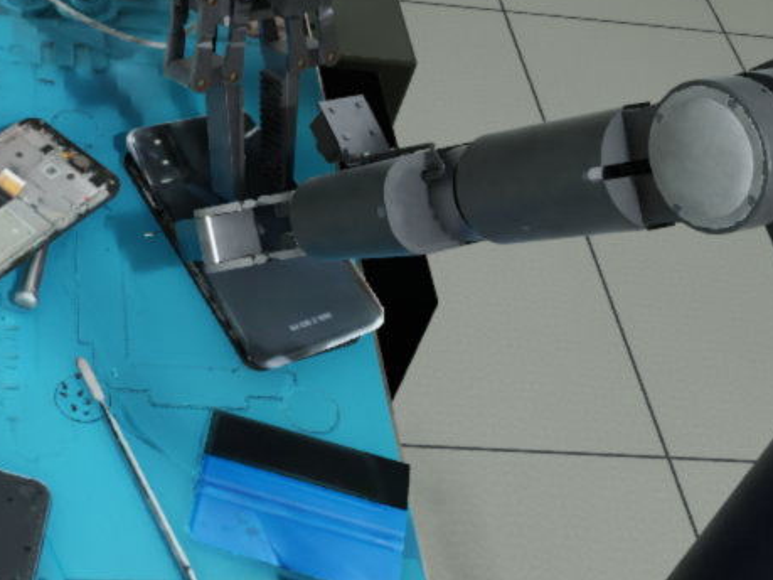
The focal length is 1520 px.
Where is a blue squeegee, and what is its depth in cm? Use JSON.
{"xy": [248, 501], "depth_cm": 71.6}
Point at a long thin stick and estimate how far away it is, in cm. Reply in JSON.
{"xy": [152, 503], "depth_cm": 70.6}
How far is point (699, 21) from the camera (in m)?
2.41
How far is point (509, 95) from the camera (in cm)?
218.7
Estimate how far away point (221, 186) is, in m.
0.81
